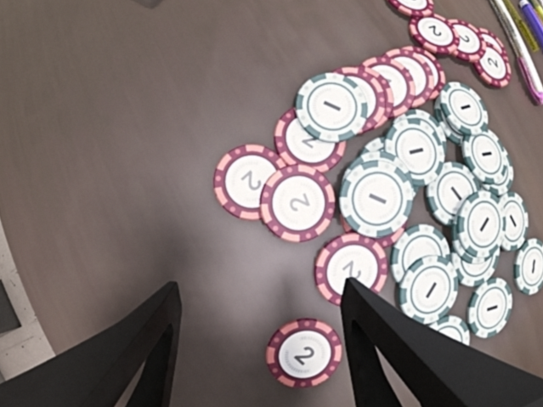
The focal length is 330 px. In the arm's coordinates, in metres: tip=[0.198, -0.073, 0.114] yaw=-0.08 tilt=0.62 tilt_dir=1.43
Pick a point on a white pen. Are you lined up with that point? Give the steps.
White pen: pixel (538, 94)
Spot straight below the gripper: (254, 278)
Error right in the picture ≈ 0.224 m
Error up in the picture ≈ 0.118 m
Picture right, in the arm's axes = (cos(yaw), sin(yaw)) = (cos(-0.08), sin(-0.08)) = (0.997, -0.080)
Picture up, in the arm's axes = (-sin(yaw), cos(yaw)) = (0.080, 0.997)
Move = error right × picture right + error up × picture up = 0.224 × (0.997, -0.080) + 0.118 × (0.080, 0.997) = (0.233, 0.100) m
Target = tip + move = (0.198, -0.073) + (0.233, 0.100) = (0.431, 0.027) m
Length of the move = √(0.233² + 0.100²) = 0.254 m
Lined up (within 0.02 m)? 0.254 ≥ 0.02, so no
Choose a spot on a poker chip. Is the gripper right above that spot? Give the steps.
Poker chip: pixel (304, 349)
Spot straight below the gripper: (254, 278)
Error right in the picture ≈ 0.026 m
Error up in the picture ≈ -0.038 m
Picture right, in the arm's axes = (cos(yaw), sin(yaw)) = (cos(-0.08), sin(-0.08)) = (0.997, -0.080)
Picture up, in the arm's axes = (-sin(yaw), cos(yaw)) = (0.080, 0.997)
Move = error right × picture right + error up × picture up = 0.026 × (0.997, -0.080) + (-0.038) × (0.080, 0.997) = (0.023, -0.040) m
Target = tip + move = (0.198, -0.073) + (0.023, -0.040) = (0.221, -0.113) m
Length of the move = √(0.023² + (-0.040)²) = 0.046 m
Lined up (within 0.02 m)? 0.046 ≥ 0.02, so no
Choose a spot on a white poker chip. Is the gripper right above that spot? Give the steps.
White poker chip: pixel (492, 171)
Spot straight below the gripper: (254, 278)
Error right in the picture ≈ 0.148 m
Error up in the picture ≈ 0.055 m
Picture right, in the arm's axes = (cos(yaw), sin(yaw)) = (cos(-0.08), sin(-0.08)) = (0.997, -0.080)
Picture up, in the arm's axes = (-sin(yaw), cos(yaw)) = (0.080, 0.997)
Move = error right × picture right + error up × picture up = 0.148 × (0.997, -0.080) + 0.055 × (0.080, 0.997) = (0.152, 0.043) m
Target = tip + move = (0.198, -0.073) + (0.152, 0.043) = (0.350, -0.030) m
Length of the move = √(0.152² + 0.043²) = 0.158 m
Lined up (within 0.02 m)? 0.158 ≥ 0.02, so no
